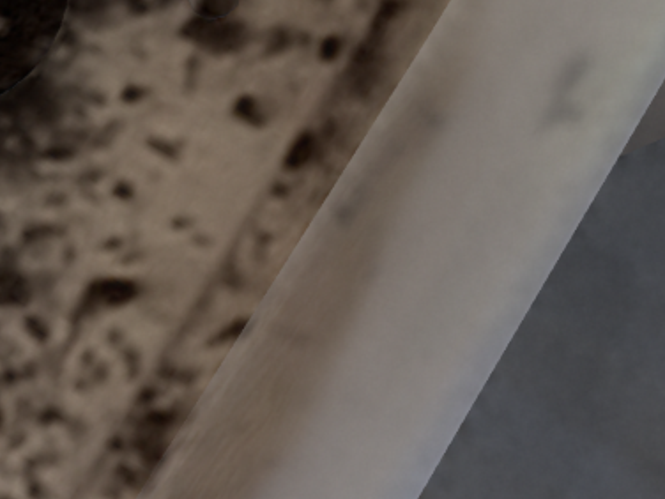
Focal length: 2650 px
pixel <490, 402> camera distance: 68.8 cm.
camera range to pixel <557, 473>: 68.4 cm.
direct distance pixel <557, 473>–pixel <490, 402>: 2.5 cm.
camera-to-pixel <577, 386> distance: 69.3 cm.
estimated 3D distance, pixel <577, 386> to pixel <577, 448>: 1.7 cm.
